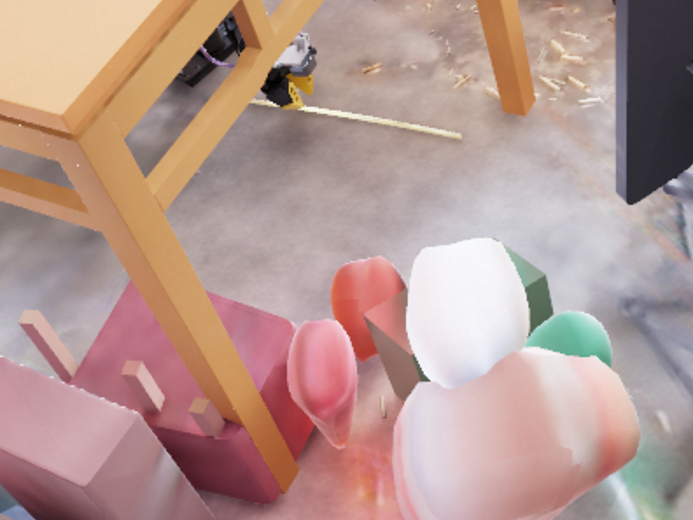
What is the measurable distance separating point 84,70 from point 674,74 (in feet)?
2.919

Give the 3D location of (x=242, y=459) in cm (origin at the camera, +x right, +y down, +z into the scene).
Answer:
(-15.1, 29.1, 175.6)

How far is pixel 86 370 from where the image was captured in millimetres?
1868

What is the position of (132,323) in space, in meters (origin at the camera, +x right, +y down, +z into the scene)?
(-0.332, 0.100, 1.907)

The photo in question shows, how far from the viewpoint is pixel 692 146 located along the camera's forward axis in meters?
1.907

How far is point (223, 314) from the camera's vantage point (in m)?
1.871

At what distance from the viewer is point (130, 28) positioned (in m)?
1.354

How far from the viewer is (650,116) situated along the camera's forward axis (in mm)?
1822

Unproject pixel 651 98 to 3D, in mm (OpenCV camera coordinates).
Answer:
(456, -240, 1799)

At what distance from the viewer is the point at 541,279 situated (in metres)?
1.742

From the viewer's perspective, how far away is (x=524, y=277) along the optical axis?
1.748 metres

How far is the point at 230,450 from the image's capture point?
5.695 feet

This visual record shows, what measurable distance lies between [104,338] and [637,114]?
886 mm

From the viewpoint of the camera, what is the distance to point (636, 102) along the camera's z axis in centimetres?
179.5

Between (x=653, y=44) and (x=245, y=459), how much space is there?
2.747 feet
